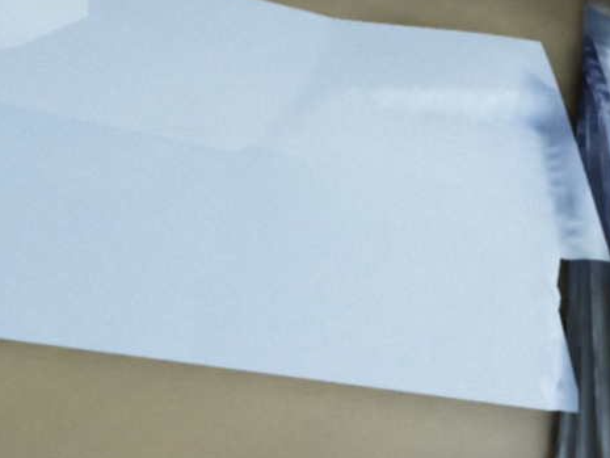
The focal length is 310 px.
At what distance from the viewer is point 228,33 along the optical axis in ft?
0.27

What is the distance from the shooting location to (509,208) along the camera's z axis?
62 mm

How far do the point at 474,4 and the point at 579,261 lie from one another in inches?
3.54

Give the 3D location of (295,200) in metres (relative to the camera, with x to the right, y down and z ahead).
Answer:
(0.000, -0.007, 0.066)

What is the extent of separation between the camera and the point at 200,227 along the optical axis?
0.216 feet

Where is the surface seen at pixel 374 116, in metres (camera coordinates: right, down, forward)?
(0.018, -0.029, 0.071)

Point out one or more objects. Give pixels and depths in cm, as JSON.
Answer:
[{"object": "paper sheet", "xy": [13, 259], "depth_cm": 6.5}]

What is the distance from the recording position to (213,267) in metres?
0.06

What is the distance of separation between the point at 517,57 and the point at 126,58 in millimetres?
99

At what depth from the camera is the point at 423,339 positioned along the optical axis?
0.182ft

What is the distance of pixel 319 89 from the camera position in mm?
75

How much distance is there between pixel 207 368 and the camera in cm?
6.2

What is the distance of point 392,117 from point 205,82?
4.6cm

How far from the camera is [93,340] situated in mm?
60
